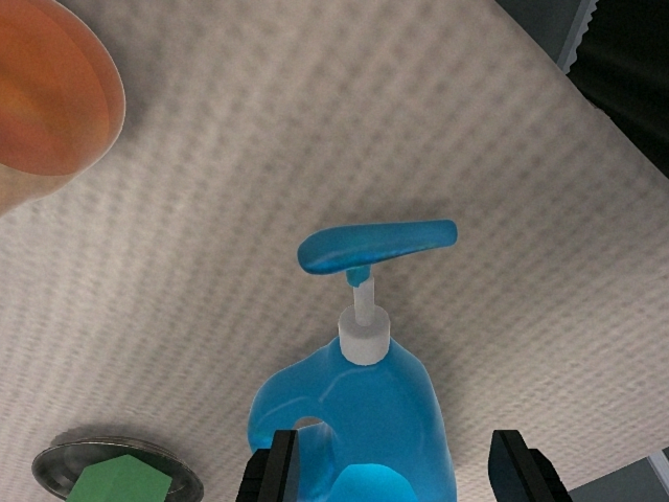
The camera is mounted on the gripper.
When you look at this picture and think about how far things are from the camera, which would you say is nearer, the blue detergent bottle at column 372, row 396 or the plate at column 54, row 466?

blue detergent bottle

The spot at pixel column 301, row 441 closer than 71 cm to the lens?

Yep

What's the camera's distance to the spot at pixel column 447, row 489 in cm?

25.5

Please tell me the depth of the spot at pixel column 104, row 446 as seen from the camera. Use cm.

34.0

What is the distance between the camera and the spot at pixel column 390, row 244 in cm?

15.9

